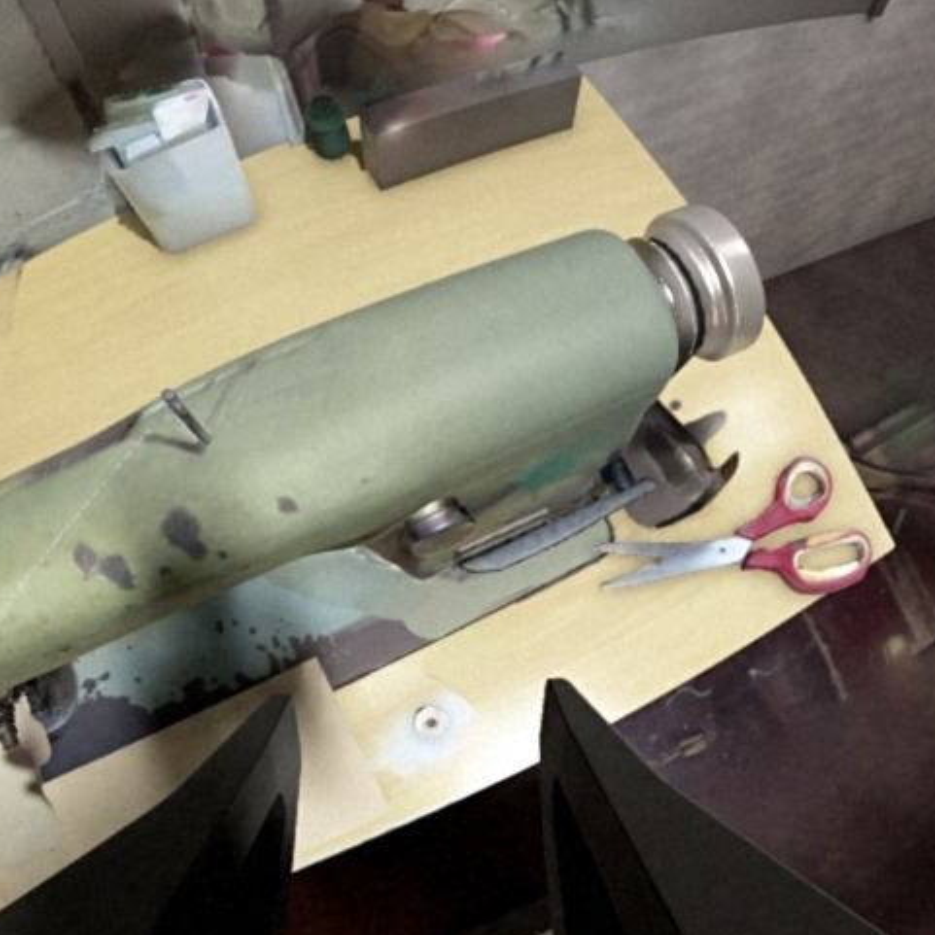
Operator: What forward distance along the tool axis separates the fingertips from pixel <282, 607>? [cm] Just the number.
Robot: 33.7
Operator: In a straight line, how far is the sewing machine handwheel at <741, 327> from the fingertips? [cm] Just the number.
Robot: 31.3
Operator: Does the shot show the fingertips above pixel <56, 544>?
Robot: no
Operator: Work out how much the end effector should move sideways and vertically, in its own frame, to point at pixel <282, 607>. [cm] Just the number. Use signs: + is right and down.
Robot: (-9.5, 23.1)
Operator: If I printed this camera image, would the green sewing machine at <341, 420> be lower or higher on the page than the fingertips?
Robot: higher
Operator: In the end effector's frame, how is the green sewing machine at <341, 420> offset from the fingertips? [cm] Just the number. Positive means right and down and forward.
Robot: (-3.4, 4.0, 21.1)
